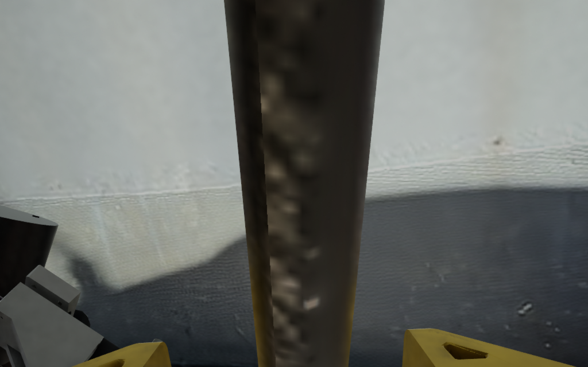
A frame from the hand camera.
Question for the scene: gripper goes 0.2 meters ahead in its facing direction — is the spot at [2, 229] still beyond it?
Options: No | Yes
No
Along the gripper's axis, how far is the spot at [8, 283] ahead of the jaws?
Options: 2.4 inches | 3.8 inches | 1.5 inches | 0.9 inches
3.8 inches
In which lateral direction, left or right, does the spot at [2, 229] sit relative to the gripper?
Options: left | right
left
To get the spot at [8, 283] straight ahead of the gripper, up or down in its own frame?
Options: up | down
down
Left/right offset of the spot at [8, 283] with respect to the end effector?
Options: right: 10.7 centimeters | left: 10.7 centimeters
left: 10.7 centimeters
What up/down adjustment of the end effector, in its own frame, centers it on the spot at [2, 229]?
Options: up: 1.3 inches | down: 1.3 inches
down: 1.3 inches
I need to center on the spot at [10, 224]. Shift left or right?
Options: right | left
left
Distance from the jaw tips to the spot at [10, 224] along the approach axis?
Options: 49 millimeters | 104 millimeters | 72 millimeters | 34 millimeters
104 millimeters
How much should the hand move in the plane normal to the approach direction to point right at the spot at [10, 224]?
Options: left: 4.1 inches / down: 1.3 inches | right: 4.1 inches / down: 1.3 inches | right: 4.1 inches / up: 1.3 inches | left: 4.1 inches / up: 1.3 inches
left: 4.1 inches / down: 1.3 inches
